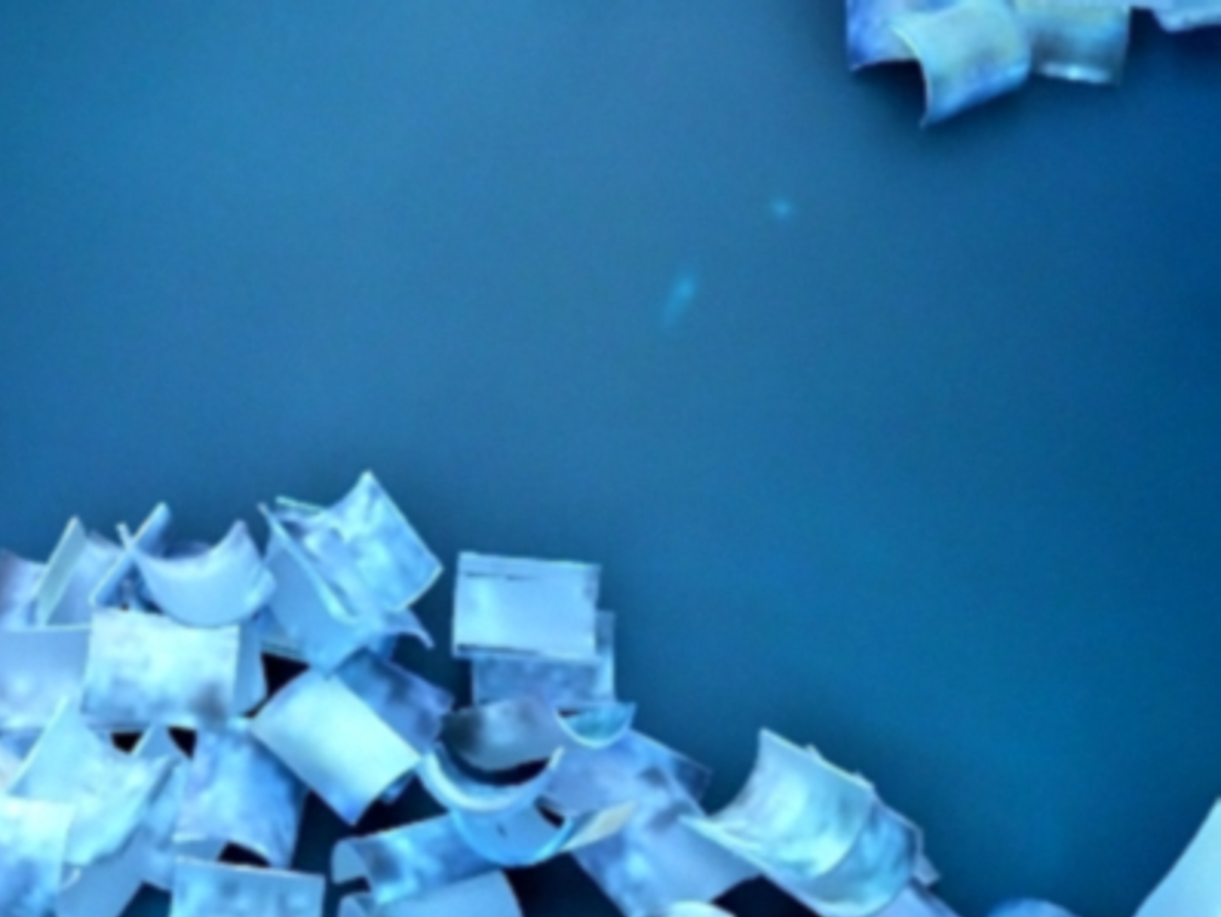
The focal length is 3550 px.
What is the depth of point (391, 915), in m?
0.289
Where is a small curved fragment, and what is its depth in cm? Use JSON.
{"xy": [489, 737], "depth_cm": 30.1}
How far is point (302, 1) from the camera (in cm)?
36.6
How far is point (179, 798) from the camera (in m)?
0.303
